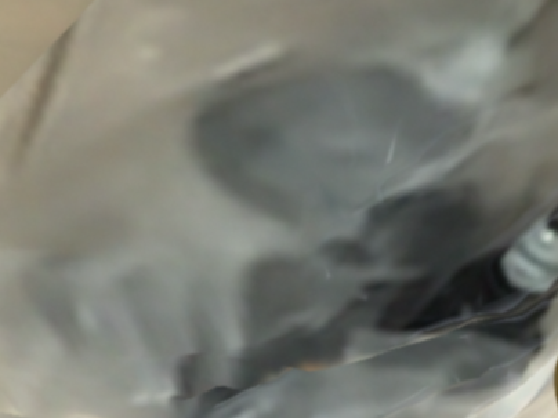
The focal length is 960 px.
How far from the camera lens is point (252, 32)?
188mm

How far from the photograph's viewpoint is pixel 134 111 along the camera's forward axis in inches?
8.11

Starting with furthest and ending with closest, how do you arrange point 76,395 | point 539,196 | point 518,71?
1. point 76,395
2. point 539,196
3. point 518,71

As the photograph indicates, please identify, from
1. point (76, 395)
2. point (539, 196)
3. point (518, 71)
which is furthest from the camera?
point (76, 395)

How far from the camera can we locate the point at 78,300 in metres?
0.24

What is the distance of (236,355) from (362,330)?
31 mm

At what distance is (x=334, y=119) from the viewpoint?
19.1 centimetres

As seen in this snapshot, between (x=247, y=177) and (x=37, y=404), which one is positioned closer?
(x=247, y=177)

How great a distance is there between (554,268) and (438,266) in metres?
0.03

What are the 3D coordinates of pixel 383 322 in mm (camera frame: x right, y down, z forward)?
(23, 25, 218)

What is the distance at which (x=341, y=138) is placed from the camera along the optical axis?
192 millimetres

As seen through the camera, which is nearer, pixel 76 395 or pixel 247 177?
pixel 247 177

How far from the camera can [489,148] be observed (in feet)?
0.68

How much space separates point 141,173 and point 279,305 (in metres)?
0.04

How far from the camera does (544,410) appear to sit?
0.31 metres

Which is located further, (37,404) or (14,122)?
(37,404)

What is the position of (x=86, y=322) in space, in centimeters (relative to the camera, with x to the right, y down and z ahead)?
(-4.8, 2.8, 23.8)

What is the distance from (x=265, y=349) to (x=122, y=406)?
4.7cm

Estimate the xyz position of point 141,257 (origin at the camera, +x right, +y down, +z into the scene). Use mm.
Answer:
(-32, 11, 226)

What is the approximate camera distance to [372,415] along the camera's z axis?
0.25m

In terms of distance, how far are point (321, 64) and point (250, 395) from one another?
10.2cm

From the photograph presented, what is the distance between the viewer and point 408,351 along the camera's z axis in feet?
0.81

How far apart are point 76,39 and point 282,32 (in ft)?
0.15
